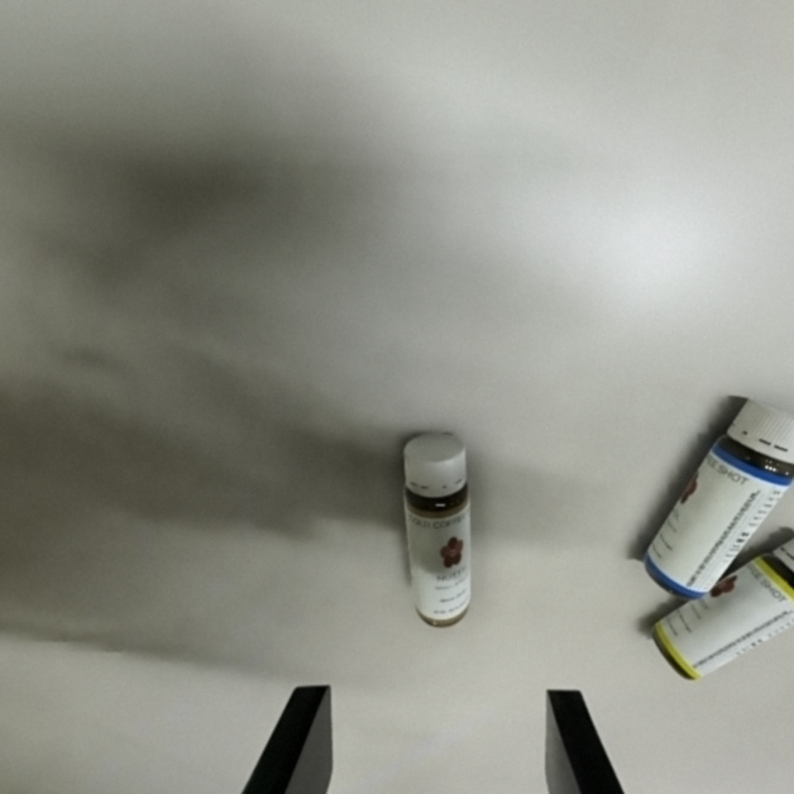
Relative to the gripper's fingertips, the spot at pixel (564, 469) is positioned 48 millimeters right, 40 millimeters up and 67 millimeters forward.
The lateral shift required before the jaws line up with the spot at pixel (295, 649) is 77 millimeters left.
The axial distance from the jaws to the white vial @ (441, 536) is 48 millimeters.
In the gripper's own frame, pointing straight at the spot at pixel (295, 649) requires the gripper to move down.
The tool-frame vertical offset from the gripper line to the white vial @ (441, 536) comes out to 21 millimeters up.
